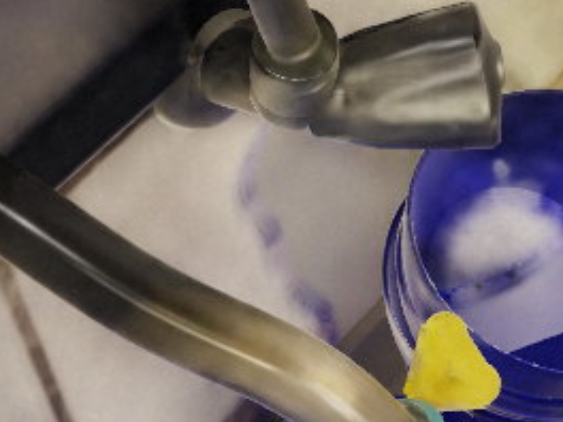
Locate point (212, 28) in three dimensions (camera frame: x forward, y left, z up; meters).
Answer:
(1.076, 0.021, 0.056)

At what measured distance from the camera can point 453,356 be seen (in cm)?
80.0

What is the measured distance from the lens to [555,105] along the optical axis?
3.805 ft

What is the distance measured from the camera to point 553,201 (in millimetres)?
1186

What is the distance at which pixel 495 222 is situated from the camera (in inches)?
46.34

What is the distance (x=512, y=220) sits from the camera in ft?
3.87

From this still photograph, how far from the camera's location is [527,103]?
1157 millimetres

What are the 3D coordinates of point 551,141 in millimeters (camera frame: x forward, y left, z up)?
(1173, -90, 23)

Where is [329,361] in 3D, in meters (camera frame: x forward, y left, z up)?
(0.765, -0.011, -0.033)

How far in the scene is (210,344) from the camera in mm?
757

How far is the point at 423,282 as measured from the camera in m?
1.11

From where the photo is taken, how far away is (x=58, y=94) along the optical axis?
1.02 m
